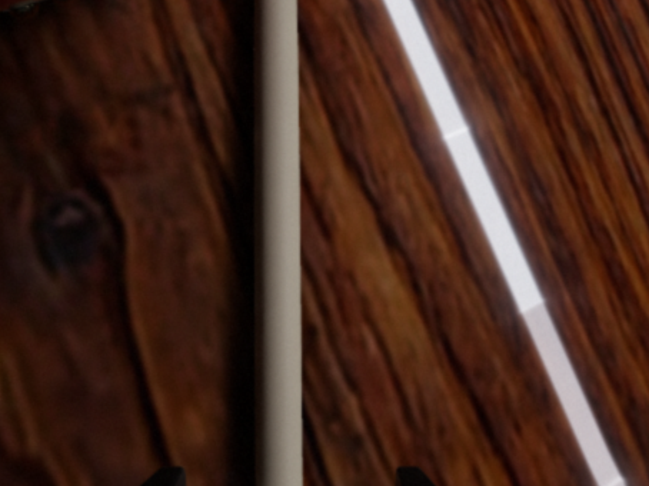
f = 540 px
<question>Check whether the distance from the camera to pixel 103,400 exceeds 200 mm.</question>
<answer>no</answer>
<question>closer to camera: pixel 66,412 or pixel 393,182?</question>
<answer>pixel 66,412</answer>
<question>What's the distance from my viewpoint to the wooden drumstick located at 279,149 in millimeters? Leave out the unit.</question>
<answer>170</answer>
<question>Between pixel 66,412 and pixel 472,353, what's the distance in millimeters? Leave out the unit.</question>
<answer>138</answer>
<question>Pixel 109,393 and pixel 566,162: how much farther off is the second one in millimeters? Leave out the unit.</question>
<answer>59</answer>
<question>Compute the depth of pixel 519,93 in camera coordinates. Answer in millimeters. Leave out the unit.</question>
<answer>221</answer>
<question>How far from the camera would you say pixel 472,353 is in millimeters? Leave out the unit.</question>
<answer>203</answer>
